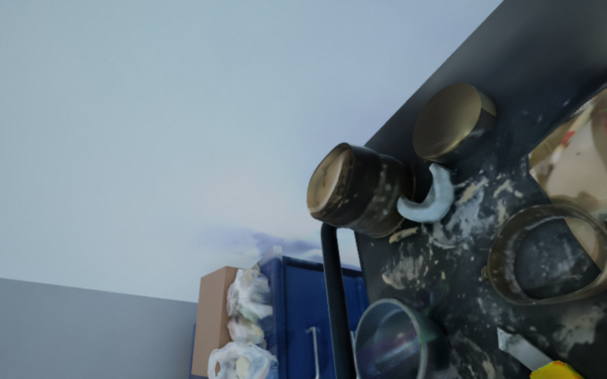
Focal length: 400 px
What's the camera depth reading for the short brown cylinder at [469, 119]? I'd say 0.456 m.
Need to know the nearer one: the dark brown round container at [360, 187] or the cardboard box at [214, 298]. The dark brown round container is closest.
quick check: the plastic bag at [243, 306] or the spot at [128, 373] closer to cam? The plastic bag at [243, 306] is closer.
Need depth of the yellow handled utility knife at [522, 350] from the camera. 0.362 m from the camera.
Can you tell how far the spot at [338, 262] is from the camera? The camera is 0.607 m from the spot at [338, 262].
closer one? the spot at [517, 376] / the spot at [429, 273] The spot at [517, 376], I think.
What depth does the camera see the spot at [16, 336] at? 1.073 m.
Check whether the spot at [510, 47] lies at a greater depth than the spot at [602, 340]. Answer yes or no. yes
